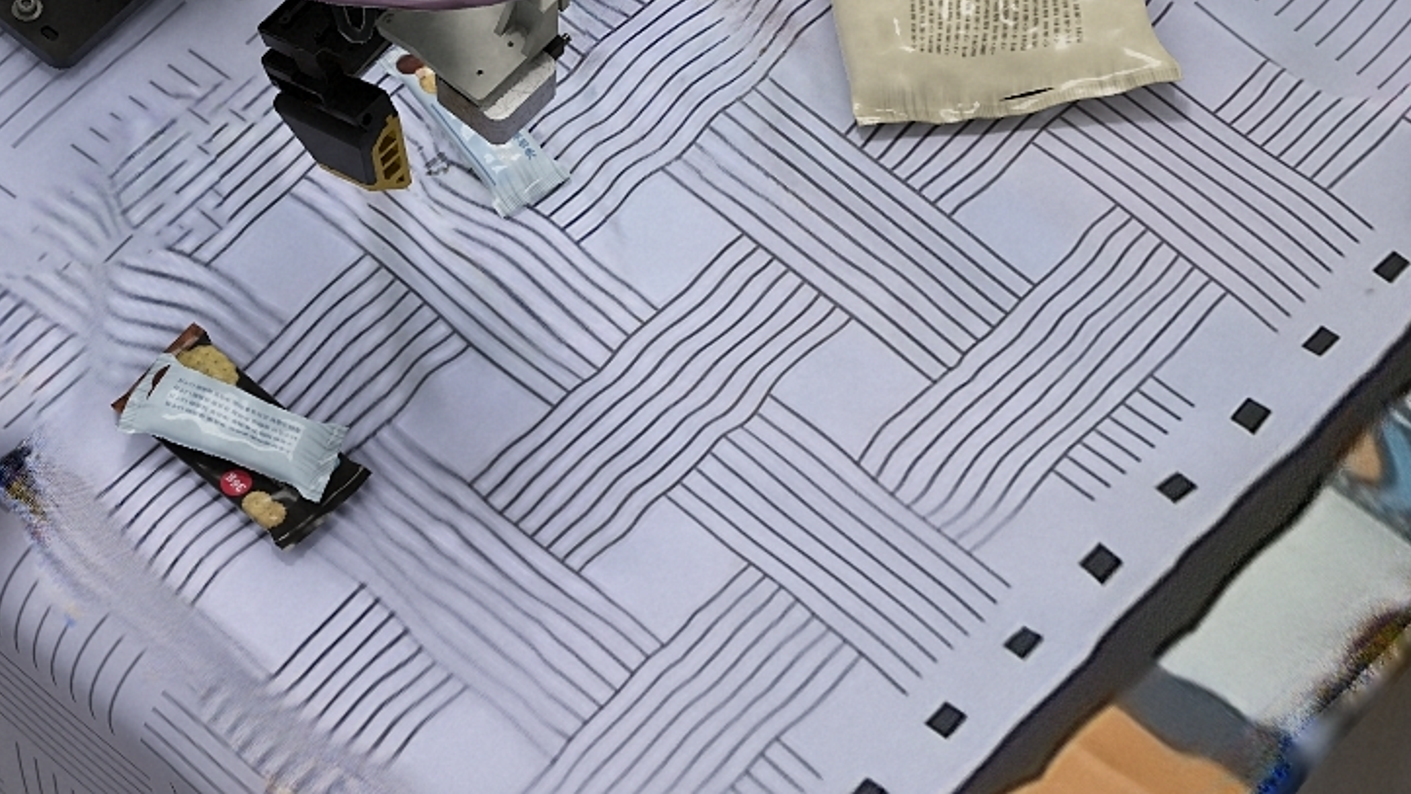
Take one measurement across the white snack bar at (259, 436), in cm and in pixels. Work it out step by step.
Actual size ≈ 10.3 cm
Opposite edges: (134, 388), (333, 465)
Apparent size = √((333 − 134)² + (465 − 388)²) = 213 px
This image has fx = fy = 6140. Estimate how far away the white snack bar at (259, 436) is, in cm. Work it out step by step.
Distance from the camera = focal length × actual size ÷ apparent size = 6140 × 10.3 ÷ 213 = 296.9 cm
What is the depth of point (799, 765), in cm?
282.7
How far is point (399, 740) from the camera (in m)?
2.844
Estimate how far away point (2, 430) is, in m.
2.936
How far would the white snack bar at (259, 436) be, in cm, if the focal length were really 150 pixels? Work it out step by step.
Distance from the camera = focal length × actual size ÷ apparent size = 150 × 10.3 ÷ 213 = 7.3 cm
